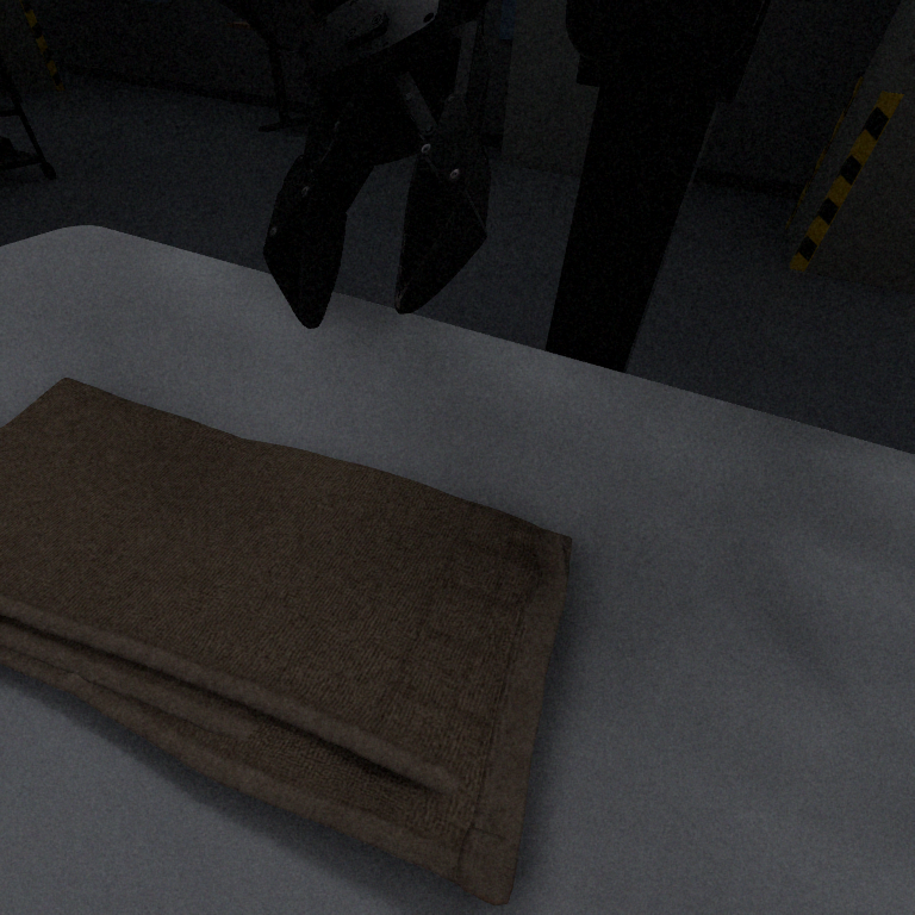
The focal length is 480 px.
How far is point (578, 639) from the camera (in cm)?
26.2
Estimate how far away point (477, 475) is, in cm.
34.6
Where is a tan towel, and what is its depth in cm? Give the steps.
Location: (324, 593)
Edges: (214, 780), (327, 456)
Apparent span = sqrt((327 - 214)^2 + (780 - 456)^2) = 343 px
Physical span ≈ 17.9 cm
Distance from the camera = focal length * physical span / apparent span = 480 * 17.9 / 343 = 25.0 cm
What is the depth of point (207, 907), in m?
0.178
